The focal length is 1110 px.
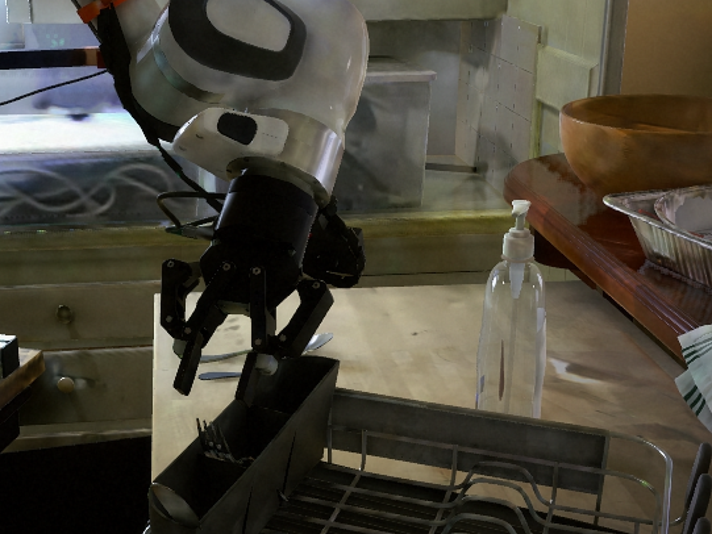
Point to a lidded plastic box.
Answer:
[0, 146]

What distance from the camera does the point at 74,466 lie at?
1.984m

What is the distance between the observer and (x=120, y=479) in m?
2.015

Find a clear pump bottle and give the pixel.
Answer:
(513, 351)

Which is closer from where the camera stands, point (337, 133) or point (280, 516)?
point (337, 133)

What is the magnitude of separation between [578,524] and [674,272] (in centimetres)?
38.8

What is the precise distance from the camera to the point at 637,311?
1.223 meters

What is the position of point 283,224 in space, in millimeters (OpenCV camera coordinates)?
(-55, -33, 850)

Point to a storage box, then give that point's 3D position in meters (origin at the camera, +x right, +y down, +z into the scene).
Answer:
(105, 195), at (-0.456, -0.131, 2.013)

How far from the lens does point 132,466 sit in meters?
2.019

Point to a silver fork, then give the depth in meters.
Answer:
(212, 449), 0.831 meters

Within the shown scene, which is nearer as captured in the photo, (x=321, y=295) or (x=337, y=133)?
(x=321, y=295)

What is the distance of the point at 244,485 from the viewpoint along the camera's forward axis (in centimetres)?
81.9

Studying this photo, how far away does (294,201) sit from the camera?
860mm

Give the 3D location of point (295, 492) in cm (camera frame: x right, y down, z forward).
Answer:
(-5.5, 20.4, 100.3)

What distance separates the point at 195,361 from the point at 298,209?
0.141 meters

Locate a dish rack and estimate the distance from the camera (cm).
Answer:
(549, 453), 99.0 cm

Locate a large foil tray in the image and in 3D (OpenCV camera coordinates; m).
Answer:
(673, 254), at (0.348, -0.014, 1.239)

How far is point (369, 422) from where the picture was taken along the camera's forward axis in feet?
3.393

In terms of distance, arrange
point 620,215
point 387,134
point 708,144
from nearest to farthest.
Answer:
point 708,144
point 620,215
point 387,134

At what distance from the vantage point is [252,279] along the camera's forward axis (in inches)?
33.20

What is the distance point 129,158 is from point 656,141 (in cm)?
100.5

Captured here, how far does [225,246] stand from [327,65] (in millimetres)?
169
